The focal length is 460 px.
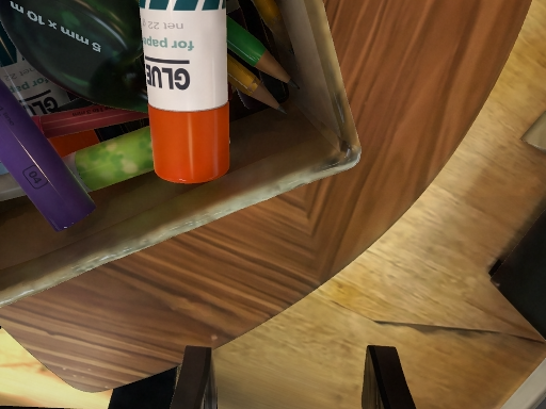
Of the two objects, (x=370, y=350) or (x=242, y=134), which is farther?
(x=242, y=134)

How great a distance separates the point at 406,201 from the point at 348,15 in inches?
4.40

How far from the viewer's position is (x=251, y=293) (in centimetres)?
28.5

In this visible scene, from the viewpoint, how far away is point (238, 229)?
26.8cm

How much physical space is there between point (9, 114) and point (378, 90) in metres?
0.174

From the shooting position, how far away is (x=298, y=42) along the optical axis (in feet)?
0.529

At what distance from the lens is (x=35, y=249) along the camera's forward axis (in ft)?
0.605

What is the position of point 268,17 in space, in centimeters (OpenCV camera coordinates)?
(-0.2, -6.9, 17.0)

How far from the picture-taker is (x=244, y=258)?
0.275 m

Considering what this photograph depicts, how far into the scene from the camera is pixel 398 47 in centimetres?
24.0

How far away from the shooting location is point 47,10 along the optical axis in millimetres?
146

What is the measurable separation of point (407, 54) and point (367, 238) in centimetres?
10.8

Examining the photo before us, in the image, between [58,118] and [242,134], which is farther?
[242,134]

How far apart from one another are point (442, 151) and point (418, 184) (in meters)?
0.023

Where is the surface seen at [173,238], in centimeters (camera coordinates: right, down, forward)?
(-5.7, 1.9, 26.5)

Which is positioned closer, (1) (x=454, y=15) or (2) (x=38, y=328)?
(1) (x=454, y=15)

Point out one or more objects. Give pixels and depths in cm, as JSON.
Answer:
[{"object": "glue stick", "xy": [180, 28], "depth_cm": 13.4}, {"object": "yellow pencil", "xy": [242, 80], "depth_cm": 16.5}, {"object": "purple marker", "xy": [28, 148], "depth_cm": 16.5}, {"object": "green pencil", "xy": [250, 52], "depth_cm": 16.2}]

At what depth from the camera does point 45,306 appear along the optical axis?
271mm
